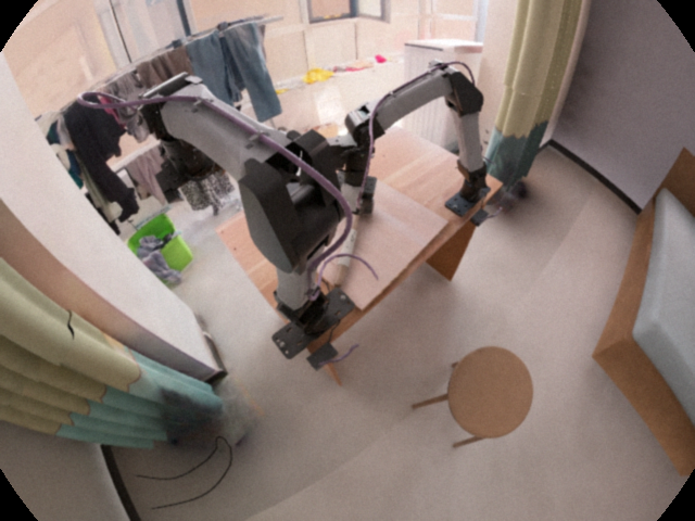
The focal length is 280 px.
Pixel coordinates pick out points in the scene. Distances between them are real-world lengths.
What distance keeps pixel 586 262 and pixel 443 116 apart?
4.983ft

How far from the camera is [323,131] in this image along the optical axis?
2.208 m

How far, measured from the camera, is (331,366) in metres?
0.874

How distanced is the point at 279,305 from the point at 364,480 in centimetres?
100.5

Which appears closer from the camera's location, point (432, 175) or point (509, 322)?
point (432, 175)

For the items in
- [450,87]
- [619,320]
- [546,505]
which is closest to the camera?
[450,87]

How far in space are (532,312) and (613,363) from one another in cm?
63.1

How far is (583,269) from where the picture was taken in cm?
146.4

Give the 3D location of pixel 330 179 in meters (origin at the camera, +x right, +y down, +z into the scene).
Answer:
(-0.017, -0.080, 0.268)

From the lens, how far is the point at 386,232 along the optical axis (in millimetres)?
787

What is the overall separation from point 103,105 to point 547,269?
6.769 feet

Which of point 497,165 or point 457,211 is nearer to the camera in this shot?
point 457,211

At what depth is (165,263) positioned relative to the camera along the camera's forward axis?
4.865 feet

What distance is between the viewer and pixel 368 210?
0.794m

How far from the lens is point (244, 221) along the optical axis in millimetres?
866

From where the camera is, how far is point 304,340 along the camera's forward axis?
1.940ft

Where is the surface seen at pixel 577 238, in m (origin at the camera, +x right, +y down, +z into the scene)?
(1.752, -0.170, 1.619)
